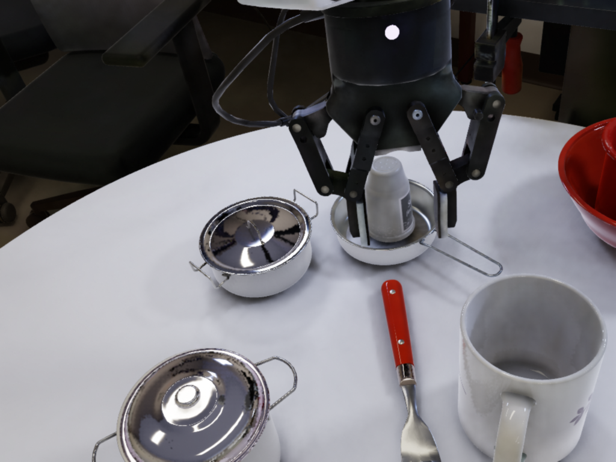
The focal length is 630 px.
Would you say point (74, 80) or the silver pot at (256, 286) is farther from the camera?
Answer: point (74, 80)
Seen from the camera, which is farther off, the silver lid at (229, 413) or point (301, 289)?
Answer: point (301, 289)
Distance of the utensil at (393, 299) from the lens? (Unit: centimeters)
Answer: 50.5
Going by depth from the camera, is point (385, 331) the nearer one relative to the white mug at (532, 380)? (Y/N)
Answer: N.
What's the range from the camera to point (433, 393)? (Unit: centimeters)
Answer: 45.3
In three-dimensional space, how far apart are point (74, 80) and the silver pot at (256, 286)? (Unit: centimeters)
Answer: 125.5
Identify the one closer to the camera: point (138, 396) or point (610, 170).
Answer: point (138, 396)
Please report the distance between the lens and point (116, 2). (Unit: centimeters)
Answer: 152.3
